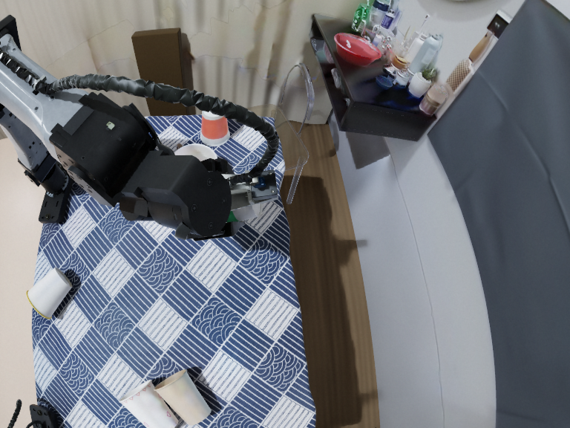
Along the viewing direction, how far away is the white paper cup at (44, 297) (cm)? 32.8
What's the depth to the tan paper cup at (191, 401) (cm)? 32.8
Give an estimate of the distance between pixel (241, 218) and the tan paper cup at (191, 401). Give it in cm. 31.9
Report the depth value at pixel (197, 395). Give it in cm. 34.3
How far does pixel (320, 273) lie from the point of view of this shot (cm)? 129.9
